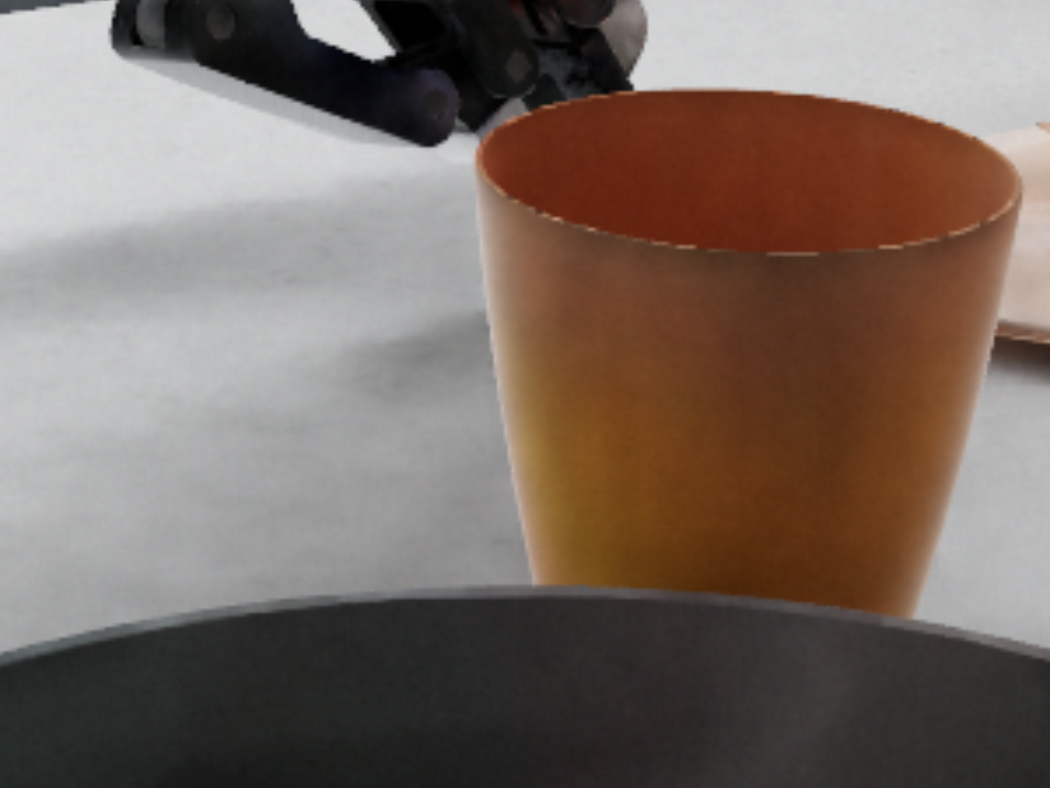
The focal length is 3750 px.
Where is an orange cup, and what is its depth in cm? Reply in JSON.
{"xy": [649, 281], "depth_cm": 50.4}
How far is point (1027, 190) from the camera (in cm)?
76.8
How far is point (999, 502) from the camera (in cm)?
62.9
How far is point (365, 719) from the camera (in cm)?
49.7
